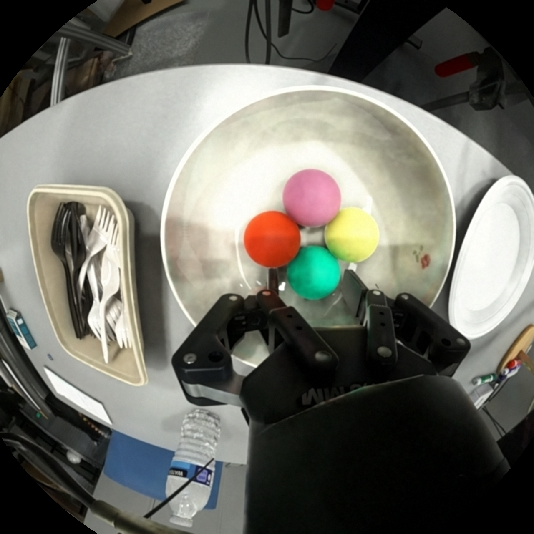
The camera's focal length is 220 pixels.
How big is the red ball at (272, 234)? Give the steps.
Physical span ~ 3.8 cm
Edge pixels: (272, 210), (272, 267)
Apparent span = 267 - 210 = 57 px
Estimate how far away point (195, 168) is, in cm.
10.1
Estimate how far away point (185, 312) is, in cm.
12.2
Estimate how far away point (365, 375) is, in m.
0.07
